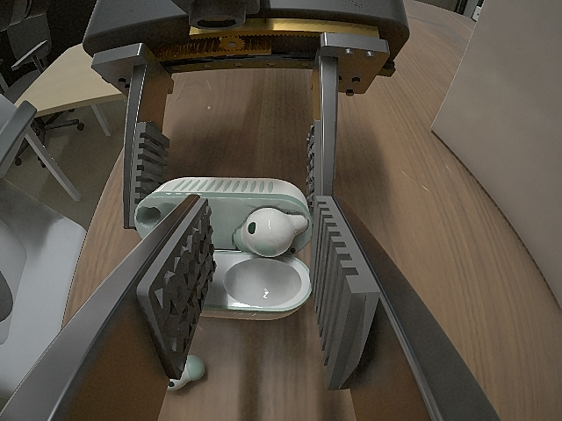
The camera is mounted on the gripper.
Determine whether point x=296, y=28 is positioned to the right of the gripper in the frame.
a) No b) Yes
b
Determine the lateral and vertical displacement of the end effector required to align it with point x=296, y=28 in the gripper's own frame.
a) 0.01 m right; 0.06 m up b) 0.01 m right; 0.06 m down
a
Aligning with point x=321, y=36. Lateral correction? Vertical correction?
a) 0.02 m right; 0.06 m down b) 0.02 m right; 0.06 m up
b
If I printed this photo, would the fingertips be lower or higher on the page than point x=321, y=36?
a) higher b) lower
b
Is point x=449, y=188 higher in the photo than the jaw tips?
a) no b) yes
b
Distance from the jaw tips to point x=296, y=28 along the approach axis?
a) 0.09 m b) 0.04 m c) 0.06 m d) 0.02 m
b
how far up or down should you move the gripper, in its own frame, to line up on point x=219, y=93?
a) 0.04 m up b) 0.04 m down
a
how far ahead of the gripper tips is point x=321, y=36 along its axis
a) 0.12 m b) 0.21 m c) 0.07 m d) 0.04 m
d
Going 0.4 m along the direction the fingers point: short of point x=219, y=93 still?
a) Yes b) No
b
